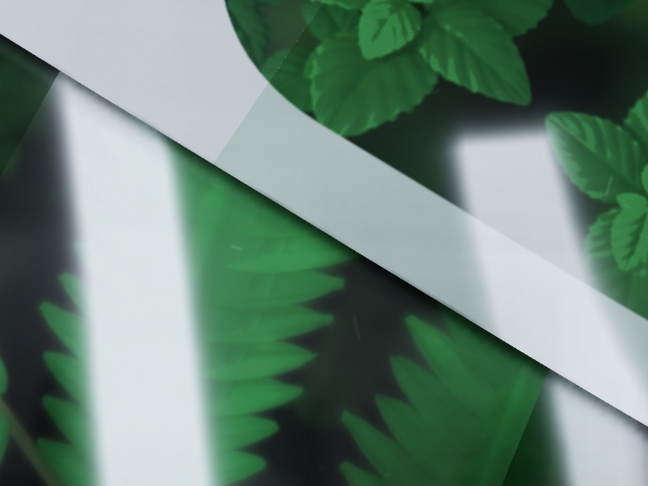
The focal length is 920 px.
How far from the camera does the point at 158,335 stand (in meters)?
0.11

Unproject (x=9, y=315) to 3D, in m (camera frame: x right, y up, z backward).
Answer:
(-0.038, -0.009, -0.110)

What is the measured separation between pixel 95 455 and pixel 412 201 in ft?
0.16

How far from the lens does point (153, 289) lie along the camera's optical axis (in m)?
0.11

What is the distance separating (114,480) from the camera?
106 millimetres

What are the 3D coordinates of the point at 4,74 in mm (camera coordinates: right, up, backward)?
(-40, 21, -116)

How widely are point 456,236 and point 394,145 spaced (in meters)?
0.01

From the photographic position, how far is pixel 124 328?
0.11m

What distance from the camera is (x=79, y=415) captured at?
0.11 meters

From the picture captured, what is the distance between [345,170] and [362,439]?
32 mm

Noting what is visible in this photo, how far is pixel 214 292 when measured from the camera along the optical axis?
0.11 m

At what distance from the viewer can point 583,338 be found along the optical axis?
10.7 cm

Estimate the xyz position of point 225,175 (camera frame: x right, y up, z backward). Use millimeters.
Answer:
(-12, 8, -115)

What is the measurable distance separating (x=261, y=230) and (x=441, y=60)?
0.101 ft

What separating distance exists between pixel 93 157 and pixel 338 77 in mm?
32

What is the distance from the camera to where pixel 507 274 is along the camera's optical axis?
0.355ft

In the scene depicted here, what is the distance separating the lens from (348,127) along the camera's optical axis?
111 mm
